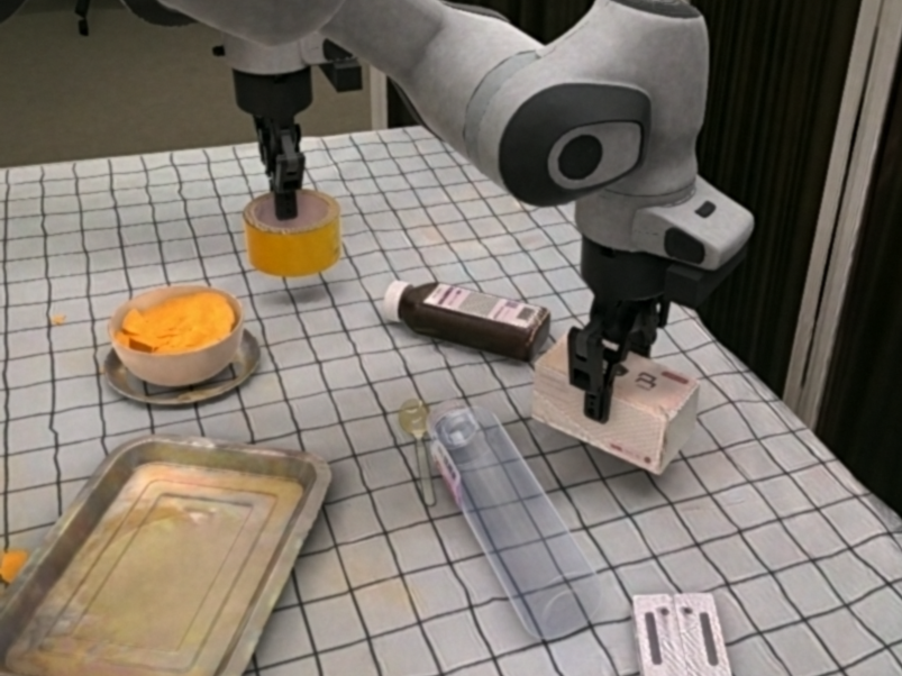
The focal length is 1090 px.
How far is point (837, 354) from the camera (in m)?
1.340
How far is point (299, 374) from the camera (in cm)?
102.6
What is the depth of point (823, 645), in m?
0.792
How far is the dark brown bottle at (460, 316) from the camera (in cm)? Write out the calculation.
True size: about 15.4 cm
Edges: (398, 301), (548, 338)
Size in pixels = sqrt((548 - 398)^2 + (338 - 301)^2) = 154 px
Distance from the camera = focal length * true size / size in pixels = 1090 * 15.4 / 154 = 109.0 cm
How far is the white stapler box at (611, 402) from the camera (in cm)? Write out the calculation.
True size: about 8.4 cm
Edges: (594, 445), (633, 352)
Size in pixels = sqrt((633 - 594)^2 + (445 - 352)^2) = 101 px
Distance from the camera = focal length * true size / size in pixels = 1090 * 8.4 / 101 = 90.7 cm
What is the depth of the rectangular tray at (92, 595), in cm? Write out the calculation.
True size: about 18.8 cm
Edges: (32, 552), (281, 590)
Size in pixels = sqrt((281 - 32)^2 + (590 - 552)^2) = 252 px
Distance from the camera = focal length * true size / size in pixels = 1090 * 18.8 / 252 = 81.3 cm
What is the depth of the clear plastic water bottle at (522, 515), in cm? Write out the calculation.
True size: about 6.1 cm
Edges: (479, 542), (549, 499)
Size in pixels = sqrt((549 - 479)^2 + (542 - 499)^2) = 82 px
Distance from the camera = focal length * true size / size in pixels = 1090 * 6.1 / 82 = 81.1 cm
